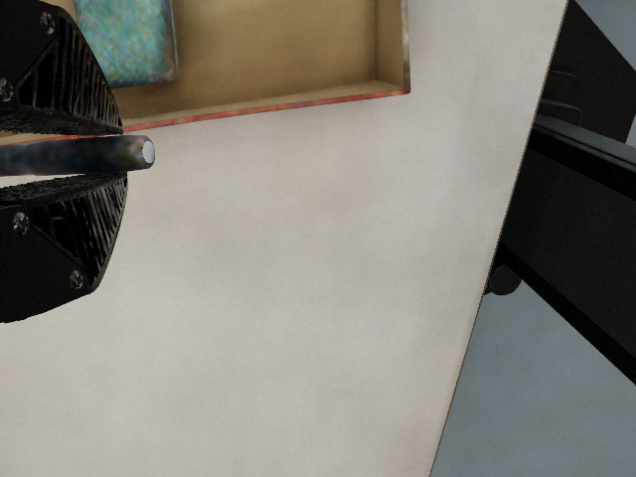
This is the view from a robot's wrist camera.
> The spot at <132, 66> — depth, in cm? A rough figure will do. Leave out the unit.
30
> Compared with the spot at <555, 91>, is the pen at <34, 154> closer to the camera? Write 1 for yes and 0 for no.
1
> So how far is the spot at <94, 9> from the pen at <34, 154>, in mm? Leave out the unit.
131
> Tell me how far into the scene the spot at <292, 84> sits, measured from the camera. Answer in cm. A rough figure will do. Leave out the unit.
35
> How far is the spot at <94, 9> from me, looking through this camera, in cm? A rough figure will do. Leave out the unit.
29
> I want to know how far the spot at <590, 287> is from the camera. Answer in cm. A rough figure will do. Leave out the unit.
52
